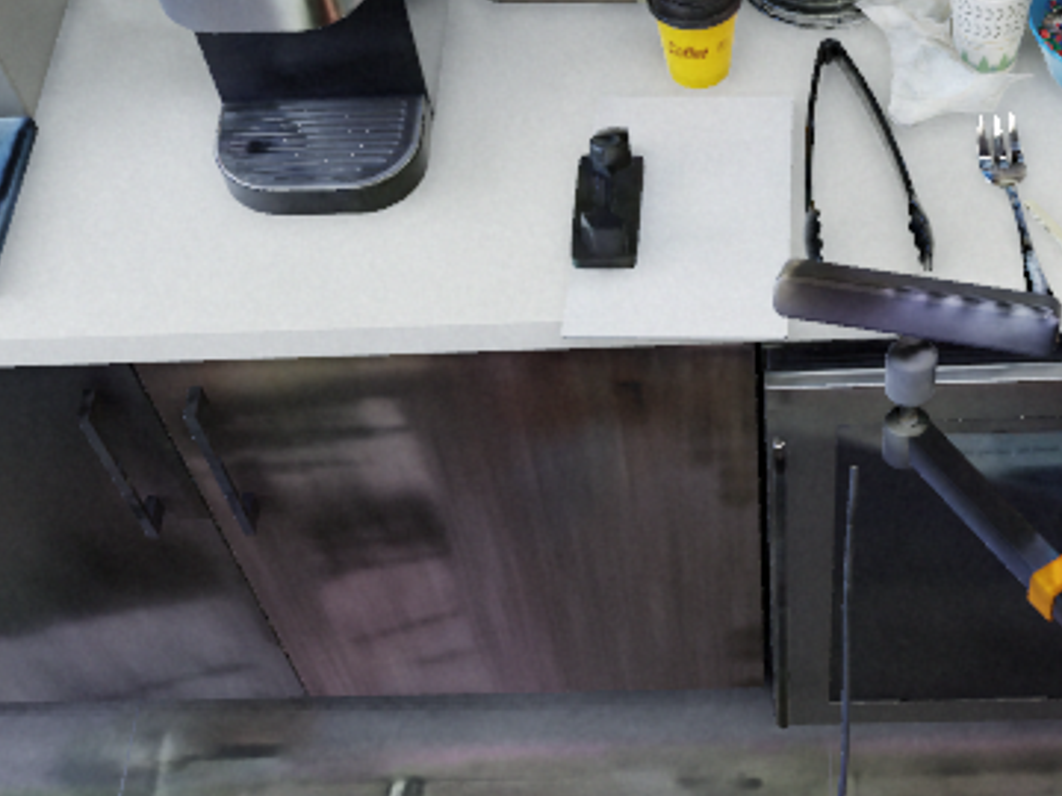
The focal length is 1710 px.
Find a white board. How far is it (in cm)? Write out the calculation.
Pixel: (671, 257)
Edges: (572, 215), (789, 220)
Size in pixels = sqrt((789 - 572)^2 + (220 - 215)^2) = 217 px
Real size: about 20.0 cm
Depth = focal length * real size / size in pixels = 1710 * 20.0 / 217 = 157.6 cm
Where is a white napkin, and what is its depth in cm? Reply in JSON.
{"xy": [918, 28], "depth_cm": 167.3}
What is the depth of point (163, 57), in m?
1.749
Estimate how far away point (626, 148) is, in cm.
157.9
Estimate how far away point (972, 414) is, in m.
1.565
